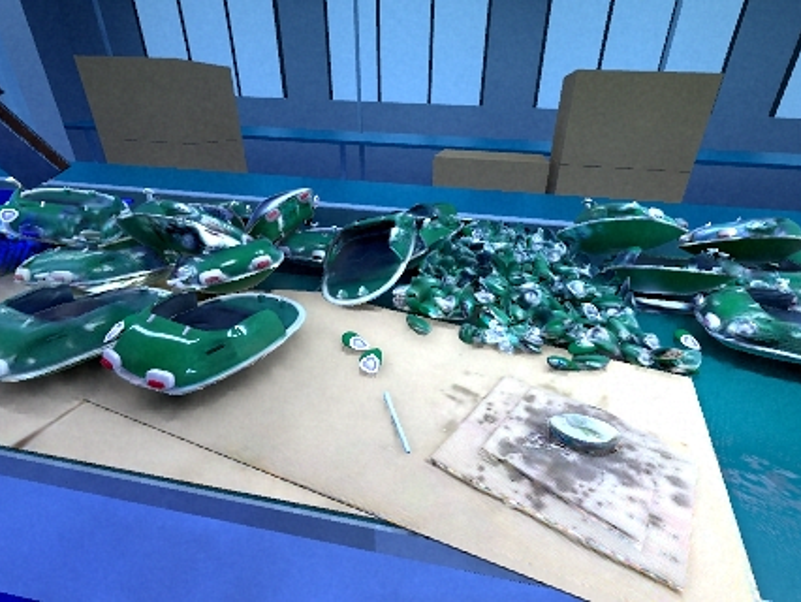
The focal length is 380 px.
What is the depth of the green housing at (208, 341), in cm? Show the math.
Real size ≈ 14.2 cm
Opposite edges: (114, 327), (270, 351)
Size in pixels = √((270 − 114)² + (351 − 327)²) = 158 px
Distance = focal length × real size ÷ size in pixels = 380 × 14.2 ÷ 158 = 34.2 cm
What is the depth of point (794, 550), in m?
0.25
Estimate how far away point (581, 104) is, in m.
1.66
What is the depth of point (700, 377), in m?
0.41
